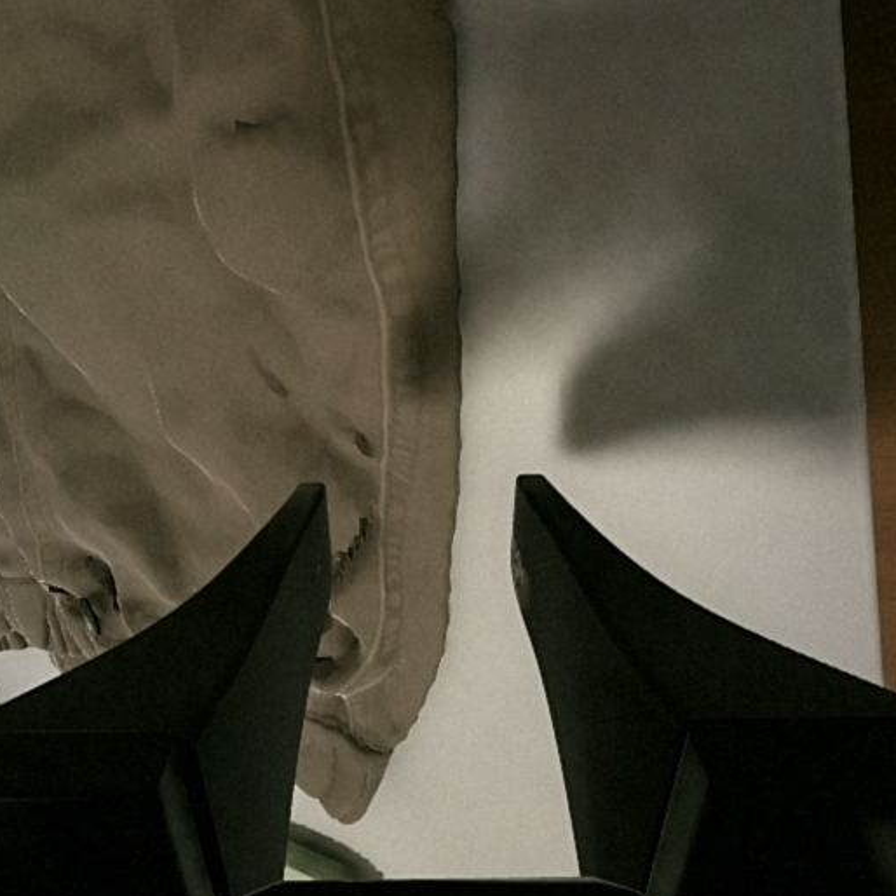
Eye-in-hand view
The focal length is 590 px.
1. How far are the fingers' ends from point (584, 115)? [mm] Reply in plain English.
From the end effector fingertips to point (584, 115) it is 80 millimetres.
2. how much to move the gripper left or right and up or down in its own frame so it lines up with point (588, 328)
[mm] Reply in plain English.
The in-plane displacement from the gripper axis to point (588, 328) amounts to 34 millimetres to the right and 34 millimetres up.
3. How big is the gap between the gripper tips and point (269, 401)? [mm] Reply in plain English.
The gap between the jaw tips and point (269, 401) is about 63 millimetres.
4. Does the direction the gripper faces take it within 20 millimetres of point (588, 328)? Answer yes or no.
no
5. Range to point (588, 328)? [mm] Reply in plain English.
From the viewpoint of this photo, point (588, 328) is 121 millimetres away.
